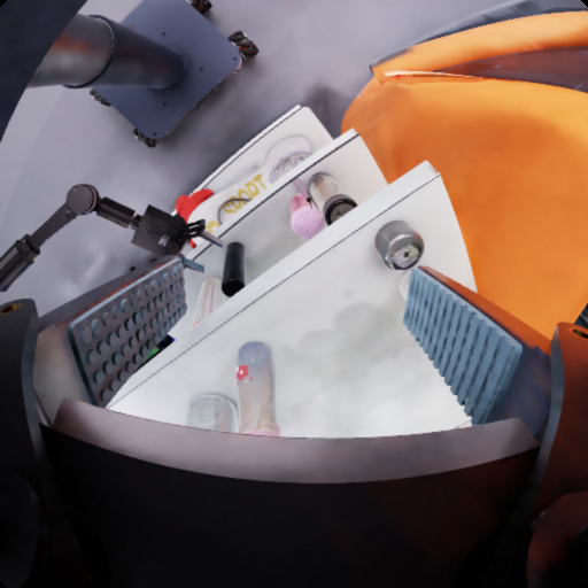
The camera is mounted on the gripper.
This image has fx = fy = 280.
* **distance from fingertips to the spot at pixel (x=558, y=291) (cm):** 43.3
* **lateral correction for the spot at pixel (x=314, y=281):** right
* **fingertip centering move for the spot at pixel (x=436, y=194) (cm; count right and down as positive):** (+19.3, -4.9)
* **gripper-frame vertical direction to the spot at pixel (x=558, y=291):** down
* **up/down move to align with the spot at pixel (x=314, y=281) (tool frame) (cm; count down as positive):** +9.0
